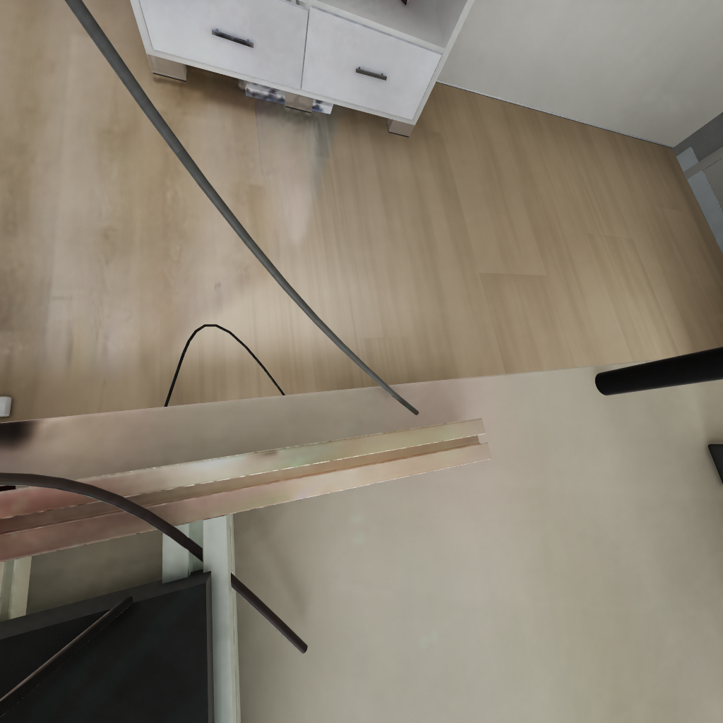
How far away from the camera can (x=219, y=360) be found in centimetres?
95.6

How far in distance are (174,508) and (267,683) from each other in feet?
0.489

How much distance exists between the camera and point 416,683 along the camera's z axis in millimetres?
239

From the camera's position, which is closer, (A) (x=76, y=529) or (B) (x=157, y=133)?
(A) (x=76, y=529)

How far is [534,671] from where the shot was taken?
0.270 metres

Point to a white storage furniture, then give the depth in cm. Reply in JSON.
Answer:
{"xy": [339, 49], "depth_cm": 113.3}

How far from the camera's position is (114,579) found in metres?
0.202

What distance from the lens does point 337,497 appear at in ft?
0.848

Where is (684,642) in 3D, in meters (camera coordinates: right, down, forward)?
(0.363, 0.316, 0.327)

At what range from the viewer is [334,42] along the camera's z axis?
1.113 m

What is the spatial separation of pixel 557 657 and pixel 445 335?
1078 mm

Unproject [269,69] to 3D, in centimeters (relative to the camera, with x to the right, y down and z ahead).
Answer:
(-37.1, -117.4, 117.1)

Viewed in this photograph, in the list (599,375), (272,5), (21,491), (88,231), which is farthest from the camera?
(272,5)

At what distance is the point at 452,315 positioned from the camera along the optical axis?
1.306m

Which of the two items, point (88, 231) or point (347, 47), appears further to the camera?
point (347, 47)

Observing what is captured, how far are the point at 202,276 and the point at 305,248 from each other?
1.290 ft

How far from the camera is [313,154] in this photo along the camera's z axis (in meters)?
1.296

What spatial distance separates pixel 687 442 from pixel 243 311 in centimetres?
110.7
